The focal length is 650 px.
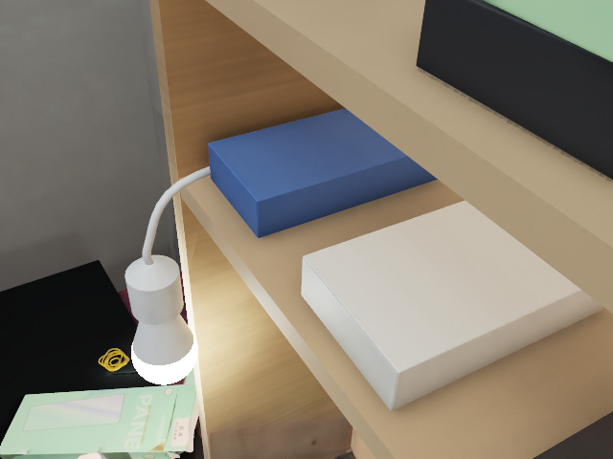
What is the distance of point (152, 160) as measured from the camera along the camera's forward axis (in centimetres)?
171.9

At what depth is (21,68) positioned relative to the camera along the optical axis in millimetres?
1412

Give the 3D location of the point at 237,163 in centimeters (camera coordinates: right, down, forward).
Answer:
(-4.4, -4.1, 40.7)

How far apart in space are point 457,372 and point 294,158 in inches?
6.86

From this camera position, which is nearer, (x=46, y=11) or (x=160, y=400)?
(x=160, y=400)

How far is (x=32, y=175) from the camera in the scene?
5.133 feet

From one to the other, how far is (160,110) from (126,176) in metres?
0.24

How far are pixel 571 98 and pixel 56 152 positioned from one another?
155.6cm

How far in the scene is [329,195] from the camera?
15.94 inches

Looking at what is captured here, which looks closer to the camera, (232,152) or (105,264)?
(232,152)

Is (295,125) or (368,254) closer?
(368,254)

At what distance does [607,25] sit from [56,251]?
5.703 ft

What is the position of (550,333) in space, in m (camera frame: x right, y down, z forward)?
(0.128, 0.055, 0.339)

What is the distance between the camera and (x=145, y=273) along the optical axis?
0.45 meters

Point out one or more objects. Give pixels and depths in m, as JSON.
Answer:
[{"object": "yellow rubber bands", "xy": [119, 352], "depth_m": 0.921}]

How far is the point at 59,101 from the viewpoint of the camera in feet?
4.92

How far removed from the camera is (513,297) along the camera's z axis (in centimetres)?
32.1

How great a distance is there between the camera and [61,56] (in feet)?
4.74
